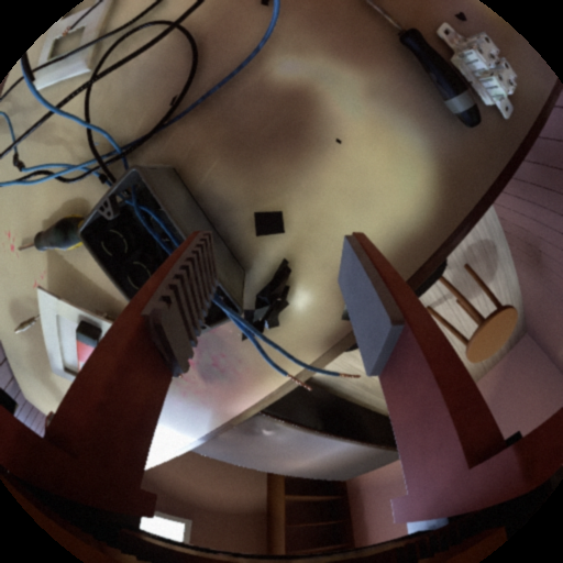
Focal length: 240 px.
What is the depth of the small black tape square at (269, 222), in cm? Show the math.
Actual size ≈ 1.9 cm
Edges: (255, 224), (283, 222)
Size in pixels = √((283 - 255)² + (224 - 222)²) = 28 px
Depth = focal length × actual size / size in pixels = 240 × 1.9 / 28 = 16.3 cm
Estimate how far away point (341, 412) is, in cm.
136.9
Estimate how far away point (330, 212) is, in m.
0.156
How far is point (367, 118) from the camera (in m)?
0.123
